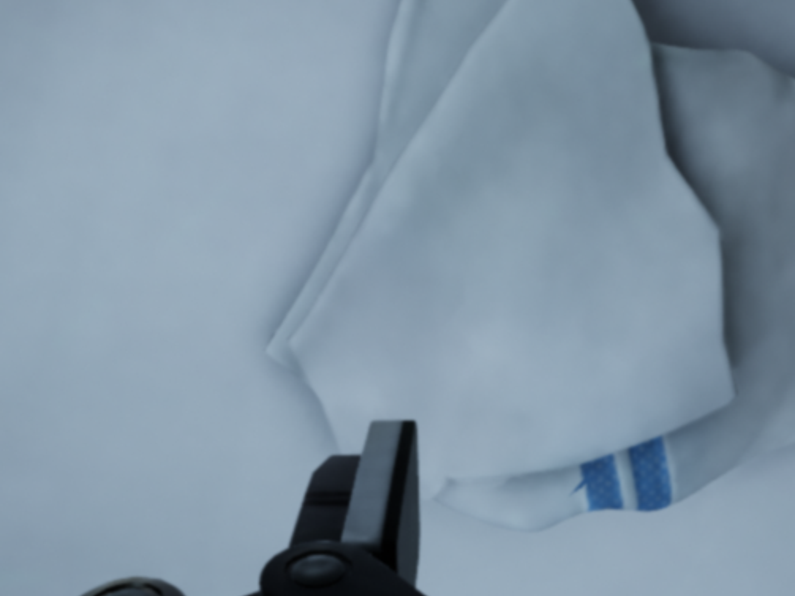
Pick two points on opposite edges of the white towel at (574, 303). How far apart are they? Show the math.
True size ≈ 13.4 cm
Edges: (493, 526), (669, 46)
Size in pixels = √((669 − 493)² + (526 − 46)²) = 511 px
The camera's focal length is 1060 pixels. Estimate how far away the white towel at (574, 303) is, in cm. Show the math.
Distance from the camera = focal length × true size ÷ size in pixels = 1060 × 13.4 ÷ 511 = 27.8 cm
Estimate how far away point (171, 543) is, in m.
0.354
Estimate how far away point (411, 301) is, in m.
0.296
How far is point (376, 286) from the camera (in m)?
0.305
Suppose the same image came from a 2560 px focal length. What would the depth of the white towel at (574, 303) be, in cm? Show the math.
Distance from the camera = focal length × true size ÷ size in pixels = 2560 × 13.4 ÷ 511 = 67.1 cm
